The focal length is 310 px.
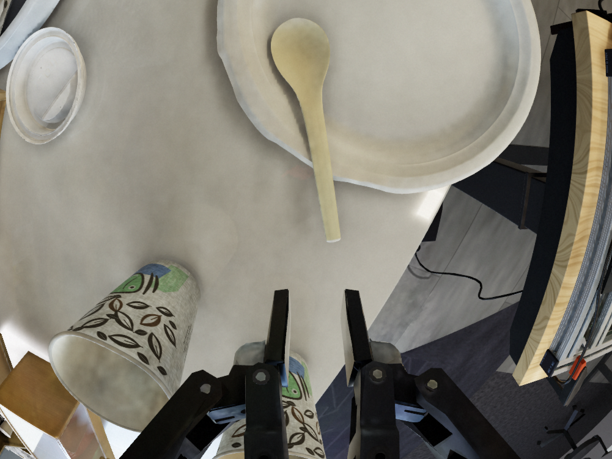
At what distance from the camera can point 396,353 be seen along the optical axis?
0.107 meters

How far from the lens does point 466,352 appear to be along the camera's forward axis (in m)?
1.440

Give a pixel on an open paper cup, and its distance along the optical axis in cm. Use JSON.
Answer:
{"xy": [145, 310], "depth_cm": 16.6}

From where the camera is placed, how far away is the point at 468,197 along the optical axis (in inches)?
44.03

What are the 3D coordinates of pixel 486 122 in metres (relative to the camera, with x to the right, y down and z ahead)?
(0.127, -0.075, 0.184)

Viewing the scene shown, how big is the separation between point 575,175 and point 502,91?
25.7 cm

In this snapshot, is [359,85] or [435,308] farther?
[435,308]

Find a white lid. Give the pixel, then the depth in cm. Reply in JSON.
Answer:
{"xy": [49, 58], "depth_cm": 16.3}

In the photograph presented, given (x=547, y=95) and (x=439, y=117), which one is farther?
(x=547, y=95)

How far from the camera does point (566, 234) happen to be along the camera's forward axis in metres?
0.331

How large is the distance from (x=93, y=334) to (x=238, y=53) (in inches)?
6.87

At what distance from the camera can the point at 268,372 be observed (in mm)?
96

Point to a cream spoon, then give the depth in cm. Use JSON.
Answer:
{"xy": [290, 41], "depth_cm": 17.2}

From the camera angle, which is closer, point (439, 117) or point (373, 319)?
point (439, 117)

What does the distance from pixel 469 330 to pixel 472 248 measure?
481mm

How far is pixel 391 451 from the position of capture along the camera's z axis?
69 millimetres

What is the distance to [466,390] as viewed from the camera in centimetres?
158.0

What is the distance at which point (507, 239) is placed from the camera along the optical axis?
1195 mm

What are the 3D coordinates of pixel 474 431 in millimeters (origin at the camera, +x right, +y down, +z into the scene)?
(53, 64, 73)

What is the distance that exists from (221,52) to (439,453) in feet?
0.734
